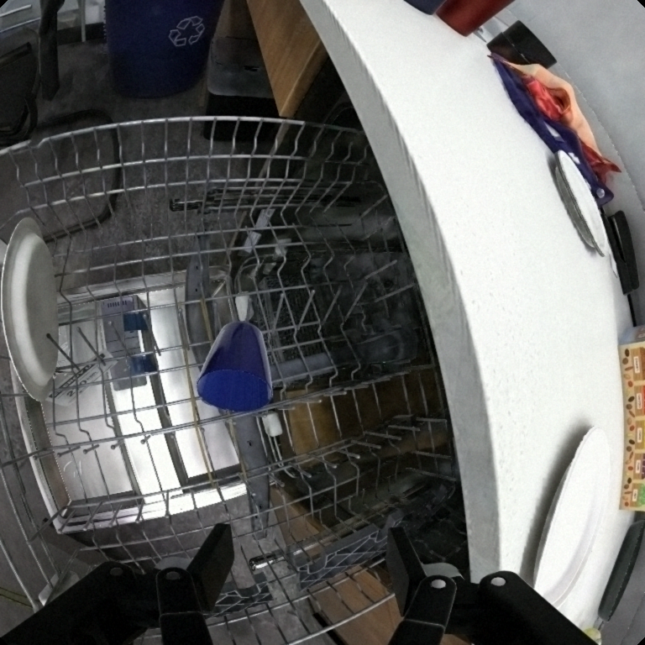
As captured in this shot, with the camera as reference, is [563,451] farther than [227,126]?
No

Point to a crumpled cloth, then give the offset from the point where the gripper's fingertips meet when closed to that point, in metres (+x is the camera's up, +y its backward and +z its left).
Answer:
[572,117], offset (0.399, -0.164, -0.373)

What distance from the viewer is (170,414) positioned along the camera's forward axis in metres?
0.65

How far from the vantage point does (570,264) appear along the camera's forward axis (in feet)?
0.77

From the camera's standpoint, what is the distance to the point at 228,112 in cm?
90.0

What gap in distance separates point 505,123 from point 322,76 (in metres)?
0.21

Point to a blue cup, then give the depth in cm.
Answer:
(238, 381), 34.6 cm

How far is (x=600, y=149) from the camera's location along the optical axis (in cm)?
39.6

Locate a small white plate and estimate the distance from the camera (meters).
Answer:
(590,220), 0.320 meters

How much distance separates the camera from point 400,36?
199 millimetres

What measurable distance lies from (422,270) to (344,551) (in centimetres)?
25.9

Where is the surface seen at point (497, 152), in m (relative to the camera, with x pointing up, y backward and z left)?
(0.145, -0.208, -0.149)

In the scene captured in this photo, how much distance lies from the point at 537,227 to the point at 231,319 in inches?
26.09

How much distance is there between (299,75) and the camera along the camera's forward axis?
0.27 m

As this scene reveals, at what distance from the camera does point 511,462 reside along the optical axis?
138 mm

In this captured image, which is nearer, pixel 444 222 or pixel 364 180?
pixel 444 222

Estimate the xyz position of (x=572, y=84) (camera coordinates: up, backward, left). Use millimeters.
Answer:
(537, -386, -563)

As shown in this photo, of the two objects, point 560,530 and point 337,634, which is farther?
point 337,634

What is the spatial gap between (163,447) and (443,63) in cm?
82.7

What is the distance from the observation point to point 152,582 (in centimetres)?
6.4
